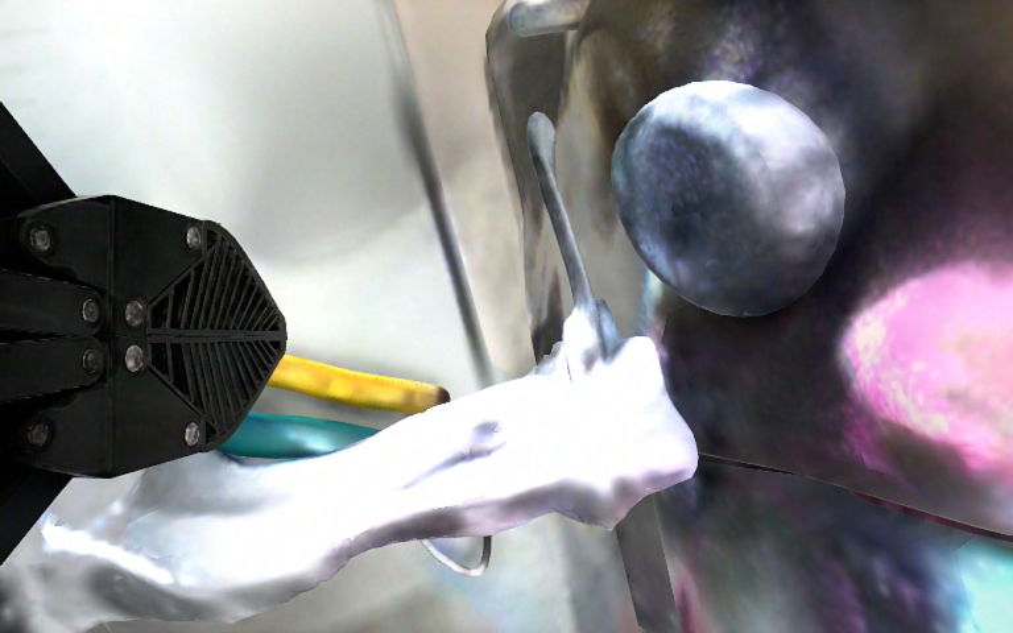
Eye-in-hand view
How wide is the sewing machine dial, so I know how far to open the claw?
[A] 5 centimetres
[B] 2 centimetres
[C] 3 centimetres
[A]
Quick one: depth of the sewing machine dial?
[A] 16 centimetres
[B] 29 centimetres
[C] 8 centimetres
[A]
